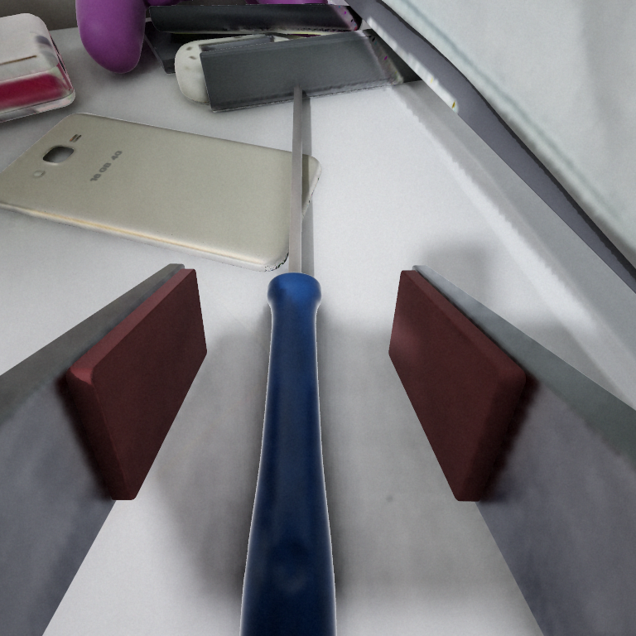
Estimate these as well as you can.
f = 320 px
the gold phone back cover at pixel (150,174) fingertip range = 12.6 cm.
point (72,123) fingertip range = 19.1 cm.
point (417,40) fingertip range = 13.2 cm.
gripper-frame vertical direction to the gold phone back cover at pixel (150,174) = Up.
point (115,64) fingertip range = 22.6 cm.
